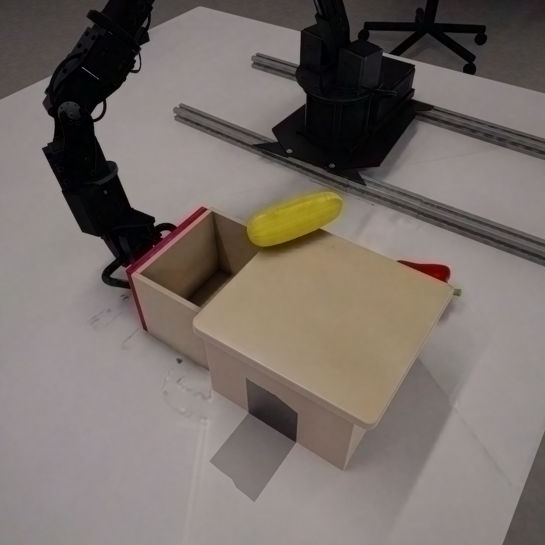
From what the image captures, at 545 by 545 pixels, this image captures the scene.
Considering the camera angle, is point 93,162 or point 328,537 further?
point 93,162

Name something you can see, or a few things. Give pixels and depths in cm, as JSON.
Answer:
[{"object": "wooden drawer box", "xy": [358, 335], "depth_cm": 38.6}, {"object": "yellow vegetable", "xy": [299, 214], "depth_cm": 43.7}]

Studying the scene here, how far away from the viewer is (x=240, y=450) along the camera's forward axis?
43.5cm

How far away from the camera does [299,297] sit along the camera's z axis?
1.352 ft

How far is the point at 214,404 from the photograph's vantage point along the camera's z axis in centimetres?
46.5

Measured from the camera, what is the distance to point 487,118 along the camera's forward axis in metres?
0.793

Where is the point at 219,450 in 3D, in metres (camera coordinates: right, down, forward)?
(-0.044, 0.149, 0.435)

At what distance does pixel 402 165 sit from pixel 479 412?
372 millimetres

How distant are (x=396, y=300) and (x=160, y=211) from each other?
13.81 inches

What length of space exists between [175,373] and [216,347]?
0.094 metres

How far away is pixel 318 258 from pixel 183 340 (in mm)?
146

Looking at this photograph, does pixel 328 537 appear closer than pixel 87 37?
Yes

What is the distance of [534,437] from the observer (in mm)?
441

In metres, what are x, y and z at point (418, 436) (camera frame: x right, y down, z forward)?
(0.125, 0.140, 0.442)

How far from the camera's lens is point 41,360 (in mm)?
498

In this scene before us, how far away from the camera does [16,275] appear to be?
57.4 cm

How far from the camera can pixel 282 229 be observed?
43.2 centimetres

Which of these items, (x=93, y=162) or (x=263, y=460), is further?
(x=93, y=162)
